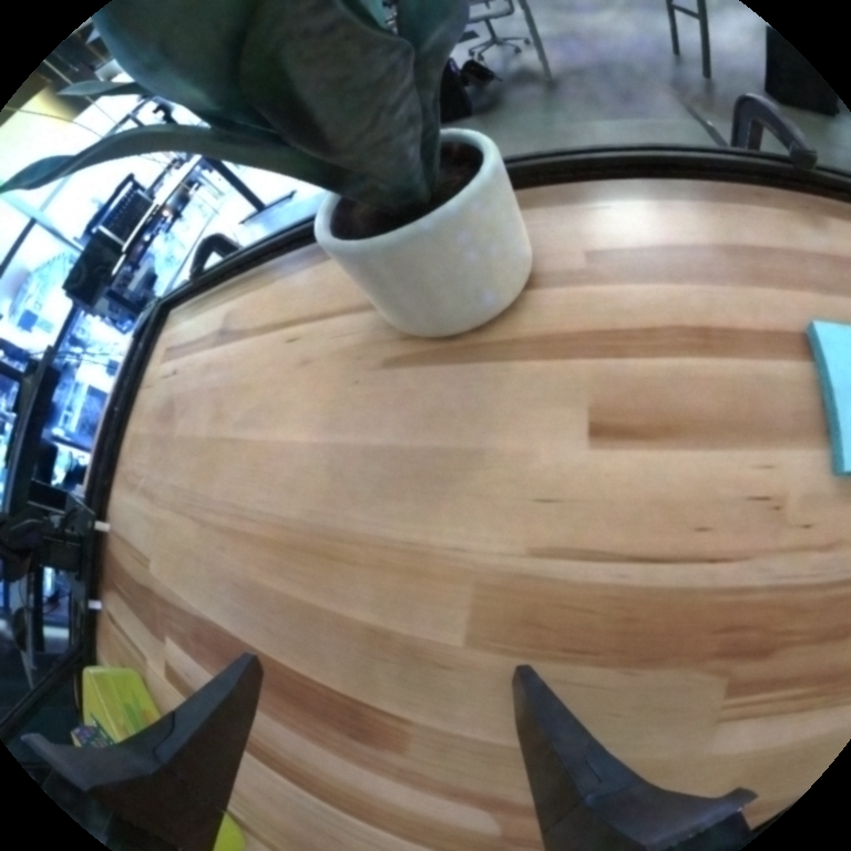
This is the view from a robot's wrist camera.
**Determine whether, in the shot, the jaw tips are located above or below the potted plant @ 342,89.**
below

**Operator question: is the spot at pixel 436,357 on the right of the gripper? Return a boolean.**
true

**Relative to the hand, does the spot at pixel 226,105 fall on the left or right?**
left

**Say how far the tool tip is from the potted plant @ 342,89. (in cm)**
16.7 centimeters

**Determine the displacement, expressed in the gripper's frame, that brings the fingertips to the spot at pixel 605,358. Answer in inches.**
right: 3.8 inches, up: 3.6 inches and forward: 3.4 inches

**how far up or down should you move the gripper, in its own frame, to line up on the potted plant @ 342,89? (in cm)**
up: 16.7 centimeters

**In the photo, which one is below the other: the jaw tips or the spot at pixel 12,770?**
the spot at pixel 12,770

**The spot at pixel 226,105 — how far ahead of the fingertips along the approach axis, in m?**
0.015 meters

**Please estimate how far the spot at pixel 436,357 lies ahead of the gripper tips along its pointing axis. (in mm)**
125 millimeters

